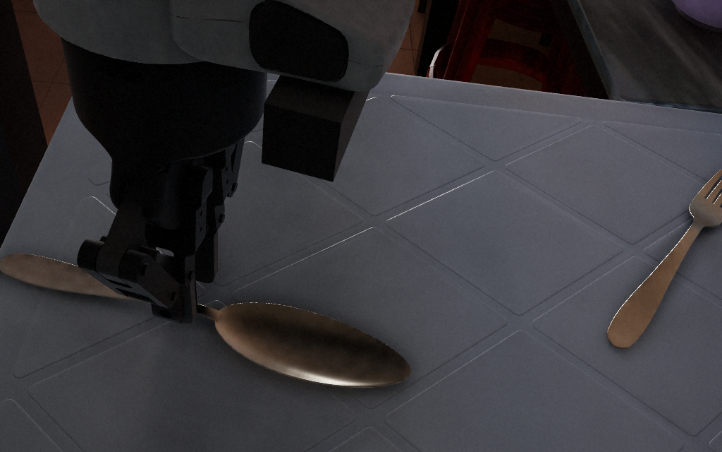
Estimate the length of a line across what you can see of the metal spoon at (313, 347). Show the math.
True span ~ 11.2 cm
Endpoints: (207, 317), (410, 375)
Span in pixels = sqrt((410 - 207)**2 + (375 - 317)**2) = 211 px
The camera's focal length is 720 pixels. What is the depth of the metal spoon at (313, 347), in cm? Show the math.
Depth = focal length * true span / span in pixels = 720 * 11.2 / 211 = 38.2 cm
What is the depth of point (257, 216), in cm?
45.1
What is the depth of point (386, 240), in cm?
45.3
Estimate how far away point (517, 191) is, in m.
0.50
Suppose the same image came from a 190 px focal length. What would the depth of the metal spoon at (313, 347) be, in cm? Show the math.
Depth = focal length * true span / span in pixels = 190 * 11.2 / 211 = 10.1 cm
